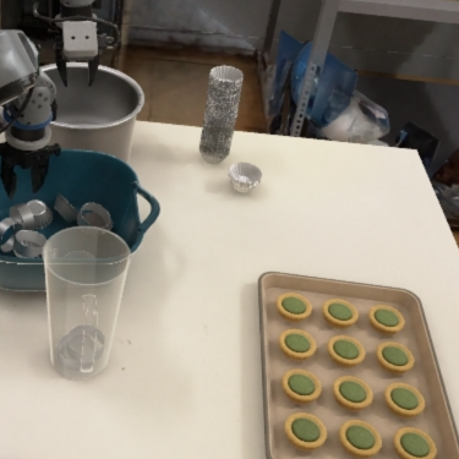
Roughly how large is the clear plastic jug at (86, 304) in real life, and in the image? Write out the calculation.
Physical span ~ 19.1 cm
Edges: (86, 226), (86, 379)
Apparent span = 379 - 226 = 153 px
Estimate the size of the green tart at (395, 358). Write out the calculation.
Physical span ~ 4.9 cm
Edges: (376, 358), (413, 358)
Apparent span = 413 - 376 = 37 px
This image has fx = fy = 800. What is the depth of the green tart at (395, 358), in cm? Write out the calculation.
Depth = focal length * physical span / apparent span = 800 * 4.9 / 37 = 105.9 cm
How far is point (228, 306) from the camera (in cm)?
112.0
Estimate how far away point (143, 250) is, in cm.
120.1
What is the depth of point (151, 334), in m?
1.06
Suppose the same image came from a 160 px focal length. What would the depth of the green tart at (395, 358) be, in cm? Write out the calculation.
Depth = focal length * physical span / apparent span = 160 * 4.9 / 37 = 21.2 cm
